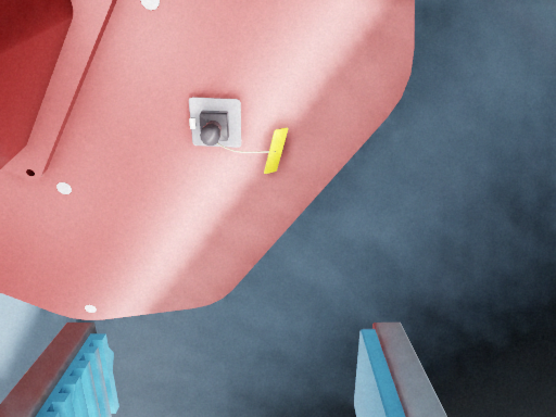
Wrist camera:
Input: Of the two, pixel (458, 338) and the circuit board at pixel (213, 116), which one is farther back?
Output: Pixel (458, 338).
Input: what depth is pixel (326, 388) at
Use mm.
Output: 1115 mm.
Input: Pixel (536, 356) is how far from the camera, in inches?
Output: 40.5 in.
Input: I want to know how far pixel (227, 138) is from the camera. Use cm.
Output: 30.6 cm.
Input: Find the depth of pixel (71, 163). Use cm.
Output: 33.8 cm.
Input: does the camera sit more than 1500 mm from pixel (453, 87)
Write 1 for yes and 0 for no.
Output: 0
